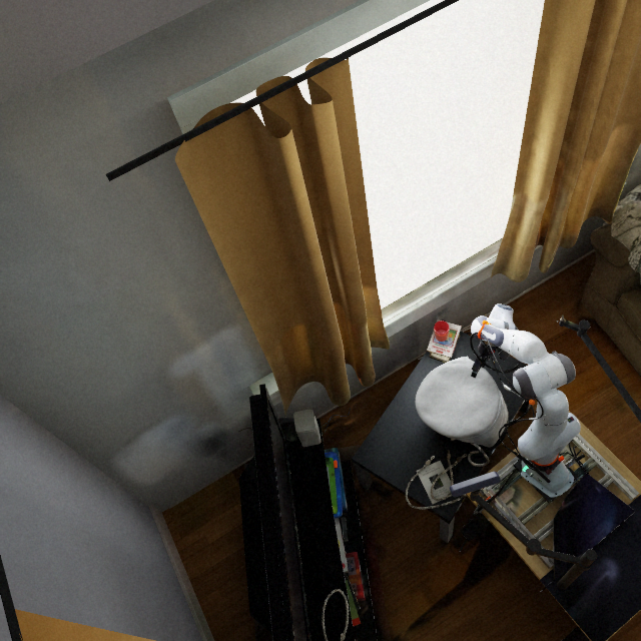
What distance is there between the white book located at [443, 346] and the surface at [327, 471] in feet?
2.9 feet.
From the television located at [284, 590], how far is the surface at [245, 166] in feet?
4.7 feet.
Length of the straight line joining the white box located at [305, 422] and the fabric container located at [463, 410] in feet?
2.4 feet.
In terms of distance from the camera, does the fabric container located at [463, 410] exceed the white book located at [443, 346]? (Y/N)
N.
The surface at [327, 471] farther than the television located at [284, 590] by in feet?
2.9 feet.
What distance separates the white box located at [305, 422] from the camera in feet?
10.5 feet.
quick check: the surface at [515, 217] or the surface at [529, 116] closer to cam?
The surface at [529, 116].
